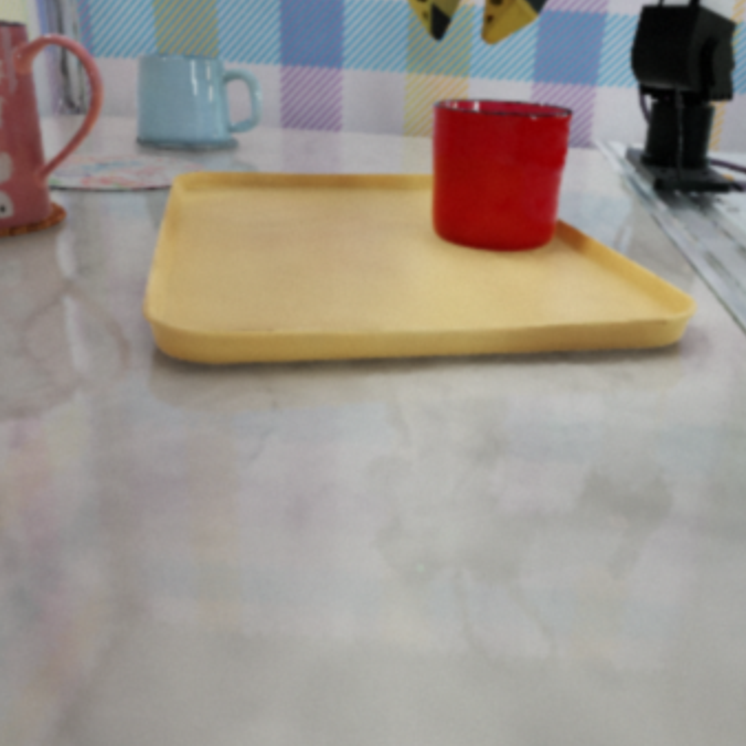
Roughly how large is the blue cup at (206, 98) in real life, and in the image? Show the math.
Actual size ≈ 13.2 cm
Opposite edges: (134, 98), (262, 98)
Size in pixels = 262 - 134 = 128 px
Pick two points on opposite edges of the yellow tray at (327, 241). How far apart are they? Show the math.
Actual size ≈ 27.6 cm
Opposite edges: (150, 268), (644, 268)
Size in pixels = 644 - 150 = 494 px
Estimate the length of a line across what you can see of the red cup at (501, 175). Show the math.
Actual size ≈ 8.3 cm
Opposite edges: (432, 174), (562, 176)
Size in pixels = √((562 - 432)² + (176 - 174)²) = 130 px
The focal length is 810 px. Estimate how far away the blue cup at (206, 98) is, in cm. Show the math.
Depth = focal length · actual size / size in pixels = 810 · 13.2 / 128 = 83.5 cm
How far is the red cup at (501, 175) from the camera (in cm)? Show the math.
Depth = focal length · actual size / size in pixels = 810 · 8.3 / 130 = 51.7 cm
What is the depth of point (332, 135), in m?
1.037
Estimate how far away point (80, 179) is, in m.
0.681
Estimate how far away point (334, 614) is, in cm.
20.7
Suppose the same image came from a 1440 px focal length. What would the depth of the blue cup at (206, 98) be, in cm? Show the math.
Depth = focal length · actual size / size in pixels = 1440 · 13.2 / 128 = 148.5 cm
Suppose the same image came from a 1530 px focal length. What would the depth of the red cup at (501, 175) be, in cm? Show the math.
Depth = focal length · actual size / size in pixels = 1530 · 8.3 / 130 = 97.7 cm
